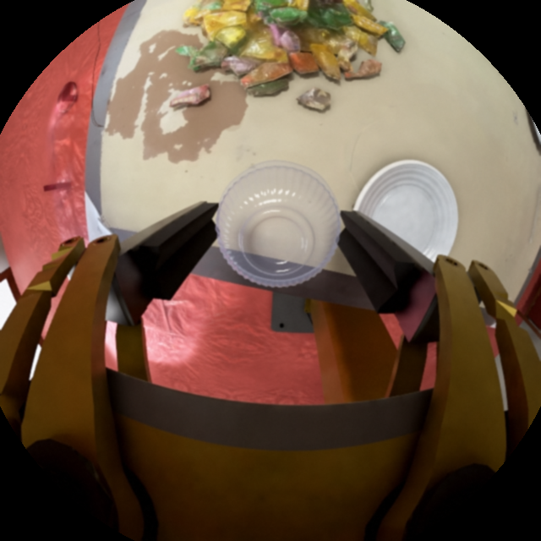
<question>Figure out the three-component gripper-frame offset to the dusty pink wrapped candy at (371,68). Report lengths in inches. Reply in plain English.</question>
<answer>To get to the dusty pink wrapped candy at (371,68): 3.0 inches right, 5.1 inches up and 1.8 inches forward.</answer>
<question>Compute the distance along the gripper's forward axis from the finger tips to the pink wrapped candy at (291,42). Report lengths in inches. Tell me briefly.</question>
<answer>Estimated 1.5 inches.</answer>
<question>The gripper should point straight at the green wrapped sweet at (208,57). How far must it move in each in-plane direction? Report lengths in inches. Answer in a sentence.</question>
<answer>I'd say 2.2 inches left and 5.2 inches up.</answer>
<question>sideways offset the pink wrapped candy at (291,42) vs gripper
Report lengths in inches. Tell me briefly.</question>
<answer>About 0.3 inches right, I think.</answer>
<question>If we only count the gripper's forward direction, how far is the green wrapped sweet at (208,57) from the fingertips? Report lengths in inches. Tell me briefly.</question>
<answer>Something like 1.5 inches.</answer>
